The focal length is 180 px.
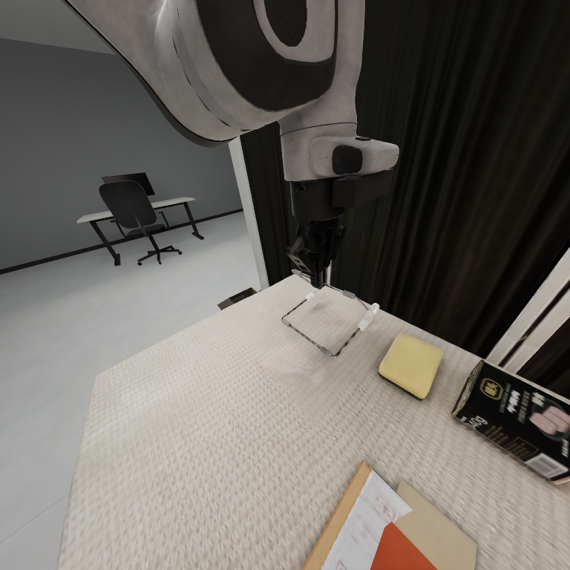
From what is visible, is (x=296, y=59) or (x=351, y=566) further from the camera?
(x=351, y=566)

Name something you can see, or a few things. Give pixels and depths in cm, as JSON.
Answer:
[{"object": "notebook", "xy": [358, 530], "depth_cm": 18.8}, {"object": "black container", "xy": [508, 410], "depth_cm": 22.2}, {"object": "yellow sponge", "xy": [412, 375], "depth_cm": 28.7}]

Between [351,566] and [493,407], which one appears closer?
[351,566]

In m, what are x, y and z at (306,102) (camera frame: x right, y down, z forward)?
(0.019, -0.155, 0.157)

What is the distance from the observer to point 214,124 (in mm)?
175

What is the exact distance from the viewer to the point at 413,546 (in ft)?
0.578

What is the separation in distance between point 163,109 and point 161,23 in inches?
2.72

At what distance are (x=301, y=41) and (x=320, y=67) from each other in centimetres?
2.0

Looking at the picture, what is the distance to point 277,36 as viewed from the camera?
115 mm

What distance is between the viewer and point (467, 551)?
171 mm

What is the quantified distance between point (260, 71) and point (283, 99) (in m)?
0.024

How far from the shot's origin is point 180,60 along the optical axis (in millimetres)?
135

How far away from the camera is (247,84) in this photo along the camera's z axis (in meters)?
0.126

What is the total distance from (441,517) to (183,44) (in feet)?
1.526

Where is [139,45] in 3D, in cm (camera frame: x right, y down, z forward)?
(-12.6, -20.8, 16.1)

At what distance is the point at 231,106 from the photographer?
0.467 feet

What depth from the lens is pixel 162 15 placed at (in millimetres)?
134

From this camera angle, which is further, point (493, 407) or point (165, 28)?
point (493, 407)
